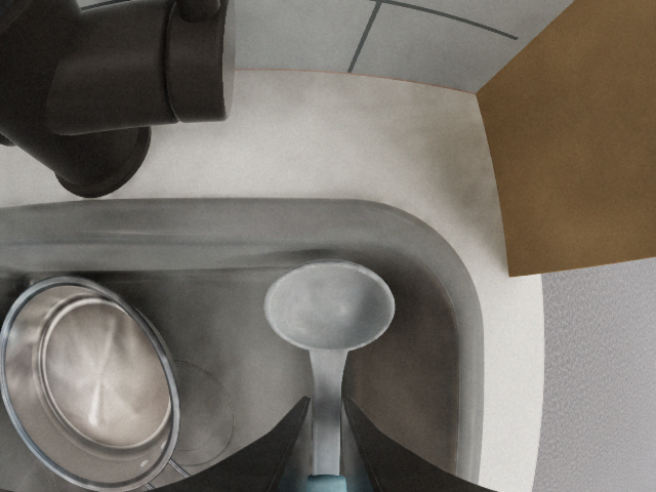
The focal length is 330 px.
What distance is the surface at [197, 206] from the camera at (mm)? 86 millimeters
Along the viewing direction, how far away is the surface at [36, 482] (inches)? 3.9 inches
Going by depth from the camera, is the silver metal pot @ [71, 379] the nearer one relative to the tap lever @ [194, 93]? No
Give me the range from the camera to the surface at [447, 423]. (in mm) 95 millimeters
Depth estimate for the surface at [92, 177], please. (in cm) 7.7 centimeters
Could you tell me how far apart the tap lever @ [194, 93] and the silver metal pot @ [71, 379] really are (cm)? 16.2 centimeters
